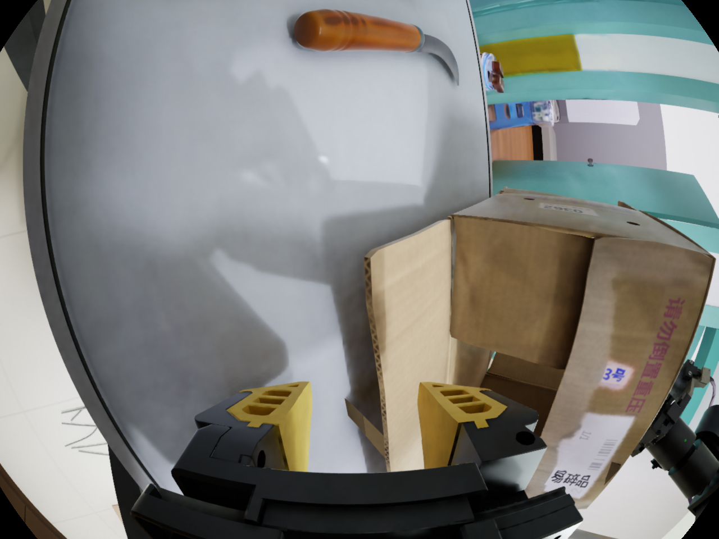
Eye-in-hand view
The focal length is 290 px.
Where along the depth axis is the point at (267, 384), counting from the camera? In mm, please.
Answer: about 132 millimetres
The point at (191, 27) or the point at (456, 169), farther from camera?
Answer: the point at (456, 169)
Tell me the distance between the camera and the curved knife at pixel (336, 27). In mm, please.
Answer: about 101 millimetres
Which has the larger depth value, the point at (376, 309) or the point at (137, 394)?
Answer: the point at (376, 309)
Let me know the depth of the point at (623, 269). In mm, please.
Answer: about 125 millimetres
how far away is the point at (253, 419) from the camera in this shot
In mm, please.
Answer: about 73 millimetres
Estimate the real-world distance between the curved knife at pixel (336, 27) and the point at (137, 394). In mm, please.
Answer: about 181 millimetres
